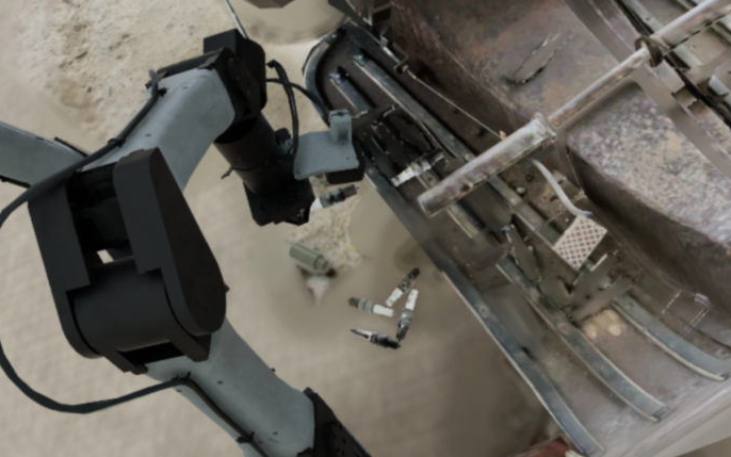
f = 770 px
<question>distance from camera to point (244, 85)?</question>
<answer>27.2 inches</answer>
<question>Please tell me the depth of the pedal at (582, 230) as seen from the camera.</question>
<answer>27.8 inches</answer>
<question>Tell me how far into the scene the long metal tube at (671, 39) sits, measured from the camera.</question>
<answer>31.5 inches</answer>
<question>How far away from the viewer does the small socket at (309, 257) sit?</question>
<answer>46.9 inches</answer>
<question>What depth does the camera see point (505, 161) at?</question>
<answer>31.5 inches</answer>
<question>Compute the depth of the spark plug at (338, 198) in camera coordinates.</question>
<answer>35.2 inches</answer>
<question>How far does the camera sit from point (177, 198)?</question>
<answer>19.8 inches</answer>
